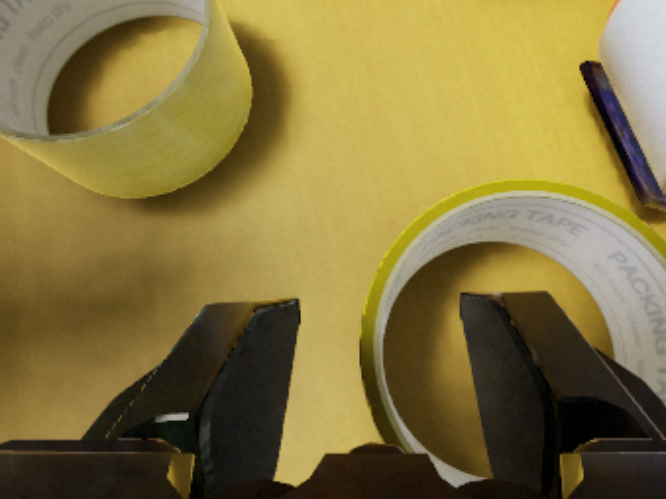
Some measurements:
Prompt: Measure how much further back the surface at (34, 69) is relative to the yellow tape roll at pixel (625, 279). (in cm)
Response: 5.7

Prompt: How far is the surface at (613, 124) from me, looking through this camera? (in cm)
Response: 15.3

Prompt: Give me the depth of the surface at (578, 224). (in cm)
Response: 13.2

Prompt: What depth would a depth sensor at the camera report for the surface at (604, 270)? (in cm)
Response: 14.3

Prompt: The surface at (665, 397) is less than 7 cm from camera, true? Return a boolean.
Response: false

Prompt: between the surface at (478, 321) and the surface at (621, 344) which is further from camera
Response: surface at (621, 344)

